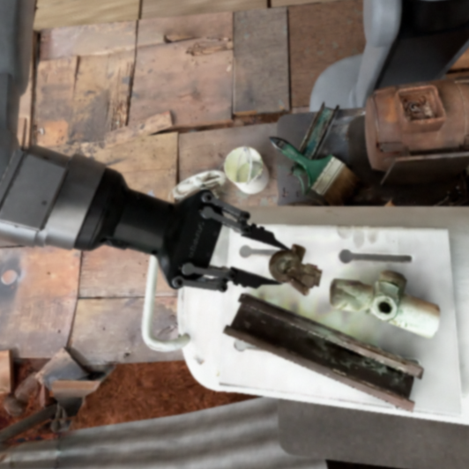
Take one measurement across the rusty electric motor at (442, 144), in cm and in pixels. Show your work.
Actual size ≈ 21.8 cm
Edge pixels: (434, 80), (447, 181)
Size in pixels = √((447 - 434)² + (181 - 80)²) = 102 px
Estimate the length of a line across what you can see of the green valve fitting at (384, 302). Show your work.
Actual size ≈ 5.3 cm
Edge pixels: (379, 320), (394, 271)
Size in pixels = √((394 - 379)² + (320 - 271)²) = 51 px
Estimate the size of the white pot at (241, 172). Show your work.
Actual size ≈ 23.6 cm
Edge pixels: (234, 149), (258, 192)
Size in pixels = √((258 - 234)² + (192 - 149)²) = 49 px
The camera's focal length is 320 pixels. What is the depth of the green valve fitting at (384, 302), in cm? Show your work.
Depth = focal length × actual size / size in pixels = 320 × 5.3 / 51 = 33.3 cm
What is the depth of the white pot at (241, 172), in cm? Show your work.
Depth = focal length × actual size / size in pixels = 320 × 23.6 / 49 = 154.1 cm
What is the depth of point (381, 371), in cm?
33.9
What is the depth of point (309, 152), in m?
0.809
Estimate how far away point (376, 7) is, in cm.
62.9
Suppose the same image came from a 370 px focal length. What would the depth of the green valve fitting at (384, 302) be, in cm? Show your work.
Depth = focal length × actual size / size in pixels = 370 × 5.3 / 51 = 38.5 cm
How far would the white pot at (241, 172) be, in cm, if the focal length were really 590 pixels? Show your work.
Depth = focal length × actual size / size in pixels = 590 × 23.6 / 49 = 284.2 cm
